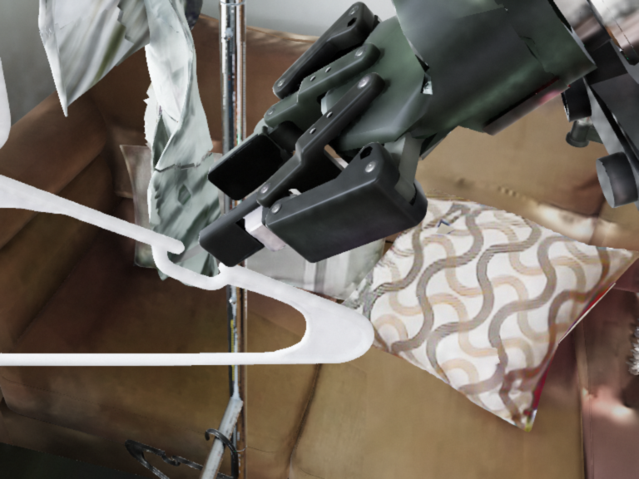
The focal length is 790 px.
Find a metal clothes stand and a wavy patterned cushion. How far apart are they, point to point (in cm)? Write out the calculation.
Metal clothes stand: at (231, 133), depth ~ 79.7 cm
Wavy patterned cushion: at (491, 273), depth ~ 160.2 cm
Gap in the image plane ~ 47.3 cm
Depth gap = 160.2 - 79.7 = 80.5 cm
Total distance = sqrt(gap in the image plane**2 + depth gap**2) = sqrt(47.3**2 + 80.5**2) = 93.4 cm
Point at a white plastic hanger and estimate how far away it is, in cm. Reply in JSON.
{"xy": [346, 325], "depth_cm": 44.2}
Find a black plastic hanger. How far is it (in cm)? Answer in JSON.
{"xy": [139, 453], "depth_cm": 124.7}
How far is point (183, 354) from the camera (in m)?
0.449
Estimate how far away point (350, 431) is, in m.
1.550
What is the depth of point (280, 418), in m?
1.552
